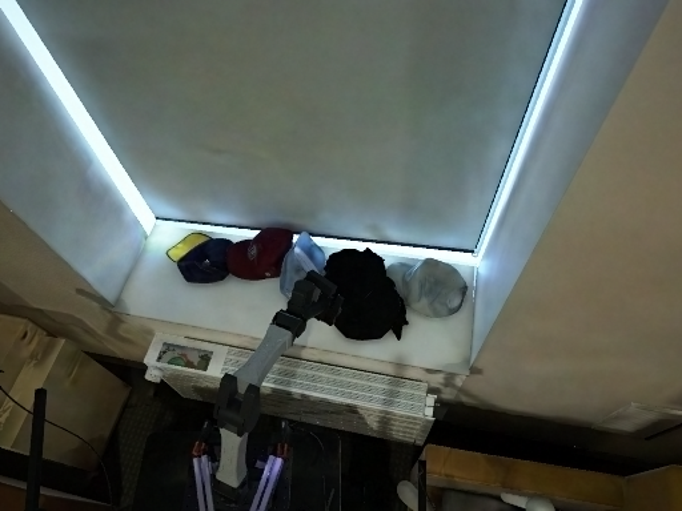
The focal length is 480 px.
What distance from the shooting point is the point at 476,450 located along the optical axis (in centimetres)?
210.7

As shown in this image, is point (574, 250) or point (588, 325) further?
point (588, 325)

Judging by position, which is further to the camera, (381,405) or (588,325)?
(381,405)

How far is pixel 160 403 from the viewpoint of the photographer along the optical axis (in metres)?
2.288

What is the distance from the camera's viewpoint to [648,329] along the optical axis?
106.4 cm

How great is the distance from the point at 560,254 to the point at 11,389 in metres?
1.888

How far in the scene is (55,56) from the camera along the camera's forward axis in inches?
48.56

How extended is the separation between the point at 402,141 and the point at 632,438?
1.401m

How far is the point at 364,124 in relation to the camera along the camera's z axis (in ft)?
4.138

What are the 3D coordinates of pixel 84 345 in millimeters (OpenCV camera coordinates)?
(-1198, 420, 2246)

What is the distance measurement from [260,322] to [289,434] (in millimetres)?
376

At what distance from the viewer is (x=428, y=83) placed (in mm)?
1121

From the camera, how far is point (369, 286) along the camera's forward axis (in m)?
1.607

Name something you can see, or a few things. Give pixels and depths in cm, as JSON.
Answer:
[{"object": "light grey cap", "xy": [425, 297], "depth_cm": 158.1}, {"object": "navy cap", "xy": [201, 257], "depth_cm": 176.4}, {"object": "dark red cap", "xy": [260, 258], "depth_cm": 166.5}]

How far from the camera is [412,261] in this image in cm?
172.0

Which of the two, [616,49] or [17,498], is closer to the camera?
[616,49]

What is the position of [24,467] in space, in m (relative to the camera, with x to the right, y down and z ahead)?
(-1.427, 0.959, 2.170)

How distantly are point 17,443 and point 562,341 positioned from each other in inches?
69.81
